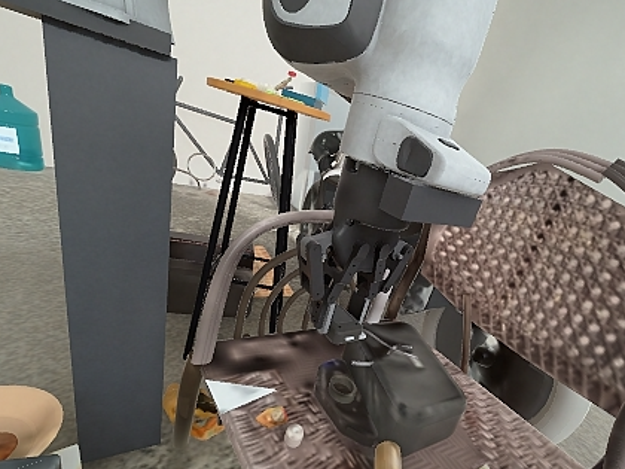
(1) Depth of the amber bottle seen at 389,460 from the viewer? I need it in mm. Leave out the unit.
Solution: 370
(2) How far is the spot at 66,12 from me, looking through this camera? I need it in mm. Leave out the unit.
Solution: 478
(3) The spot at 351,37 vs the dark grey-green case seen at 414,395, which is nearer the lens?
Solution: spot at 351,37
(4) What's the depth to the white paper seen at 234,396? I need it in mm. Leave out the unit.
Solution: 478
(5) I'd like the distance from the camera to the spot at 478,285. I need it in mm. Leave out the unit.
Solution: 657
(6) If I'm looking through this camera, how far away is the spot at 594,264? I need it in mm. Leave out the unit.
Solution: 511
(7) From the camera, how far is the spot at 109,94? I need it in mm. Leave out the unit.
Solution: 529
